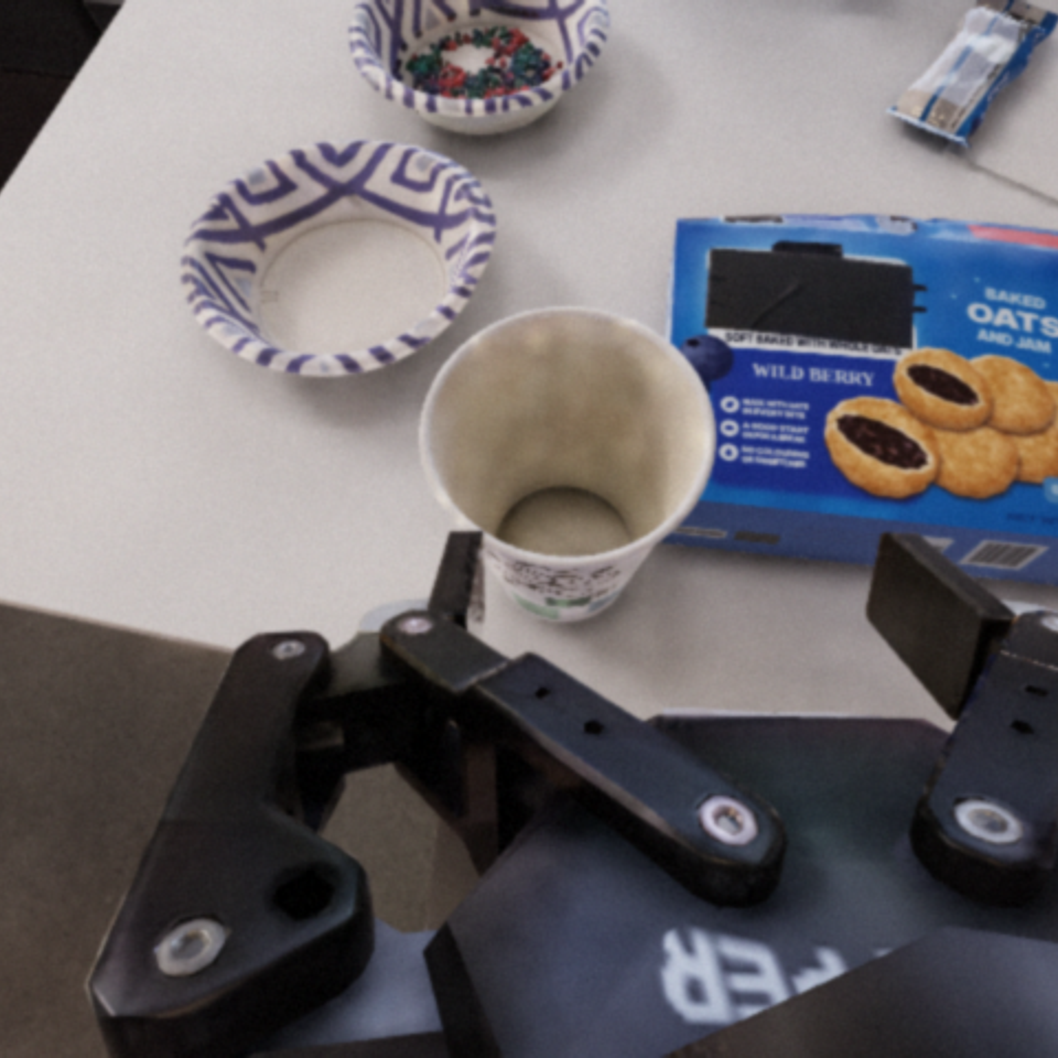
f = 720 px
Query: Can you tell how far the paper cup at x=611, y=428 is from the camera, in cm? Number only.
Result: 28
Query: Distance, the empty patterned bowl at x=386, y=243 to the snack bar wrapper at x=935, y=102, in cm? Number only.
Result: 32
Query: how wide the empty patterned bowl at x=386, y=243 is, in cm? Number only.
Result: 15
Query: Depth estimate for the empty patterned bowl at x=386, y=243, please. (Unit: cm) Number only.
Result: 39
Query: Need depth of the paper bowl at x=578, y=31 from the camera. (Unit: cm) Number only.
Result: 42
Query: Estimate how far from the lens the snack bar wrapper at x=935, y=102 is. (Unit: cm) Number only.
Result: 40
